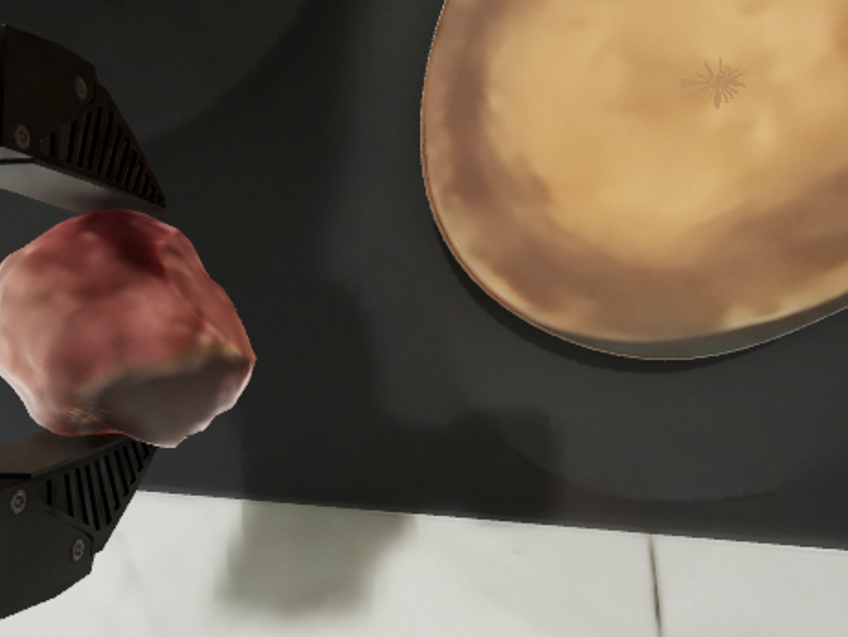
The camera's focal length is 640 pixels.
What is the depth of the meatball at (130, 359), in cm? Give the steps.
Real span ≈ 6.5 cm
Edges: (43, 233), (185, 438)
Apparent span = √((185 - 43)² + (438 - 233)²) = 249 px
Depth = focal length × real span / apparent span = 640 × 6.5 / 249 = 16.7 cm
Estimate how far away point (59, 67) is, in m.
0.141
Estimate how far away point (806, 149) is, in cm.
25.1
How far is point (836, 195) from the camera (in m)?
0.254
